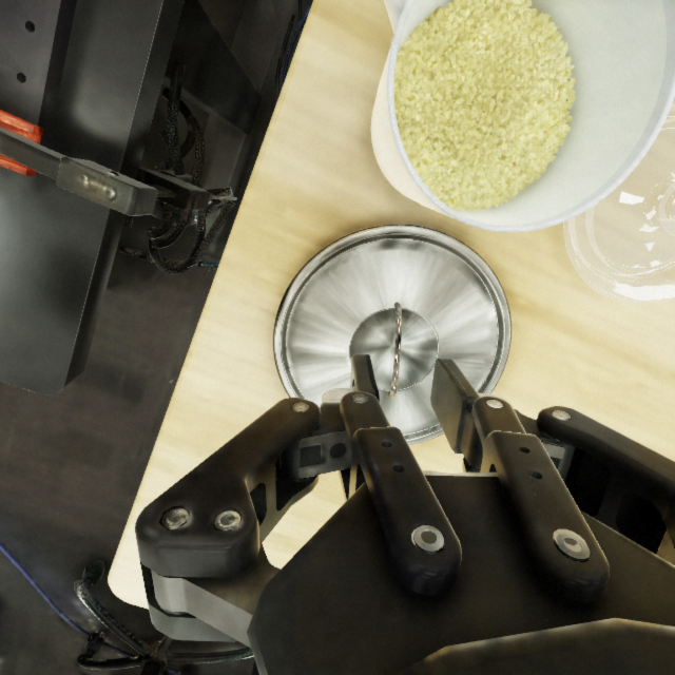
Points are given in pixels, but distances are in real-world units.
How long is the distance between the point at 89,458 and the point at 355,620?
4.253 feet

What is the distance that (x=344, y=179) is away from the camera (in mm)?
183

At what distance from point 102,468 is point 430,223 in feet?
4.10

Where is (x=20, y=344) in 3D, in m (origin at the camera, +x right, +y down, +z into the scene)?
(-0.222, 0.005, 0.281)

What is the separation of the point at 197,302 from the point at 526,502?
3.181 ft

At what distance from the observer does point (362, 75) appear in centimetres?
16.8

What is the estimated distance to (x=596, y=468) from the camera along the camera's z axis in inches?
4.60

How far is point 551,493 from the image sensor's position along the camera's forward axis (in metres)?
0.08

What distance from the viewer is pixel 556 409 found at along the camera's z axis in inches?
4.87

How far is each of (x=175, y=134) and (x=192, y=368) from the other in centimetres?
17.9

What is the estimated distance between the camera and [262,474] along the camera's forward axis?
98 millimetres

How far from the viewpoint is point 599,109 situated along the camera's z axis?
4.91 inches

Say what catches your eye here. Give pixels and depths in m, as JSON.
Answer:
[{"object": "white cup", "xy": [616, 33], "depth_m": 0.112}]

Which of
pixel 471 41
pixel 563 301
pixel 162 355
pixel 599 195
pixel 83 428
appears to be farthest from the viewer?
pixel 83 428

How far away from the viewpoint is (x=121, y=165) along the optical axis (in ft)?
0.80

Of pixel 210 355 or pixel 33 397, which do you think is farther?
pixel 33 397

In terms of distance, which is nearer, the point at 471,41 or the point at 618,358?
the point at 471,41

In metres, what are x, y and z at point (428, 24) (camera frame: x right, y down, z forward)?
(0.030, -0.101, 0.131)
